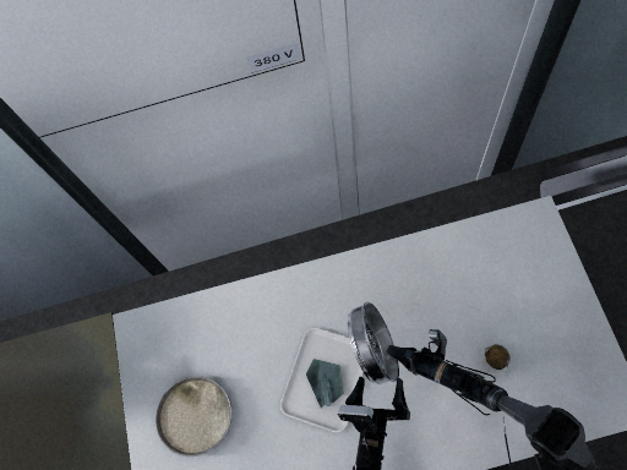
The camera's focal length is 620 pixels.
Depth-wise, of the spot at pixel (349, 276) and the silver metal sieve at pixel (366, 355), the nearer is the silver metal sieve at pixel (366, 355).
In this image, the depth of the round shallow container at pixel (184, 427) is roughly 5.6 ft.
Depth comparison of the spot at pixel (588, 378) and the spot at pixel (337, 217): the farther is the spot at pixel (337, 217).
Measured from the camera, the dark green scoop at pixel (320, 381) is 5.7 ft away.
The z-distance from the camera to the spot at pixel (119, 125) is 5.8 ft.
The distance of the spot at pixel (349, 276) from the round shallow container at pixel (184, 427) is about 2.1 ft.
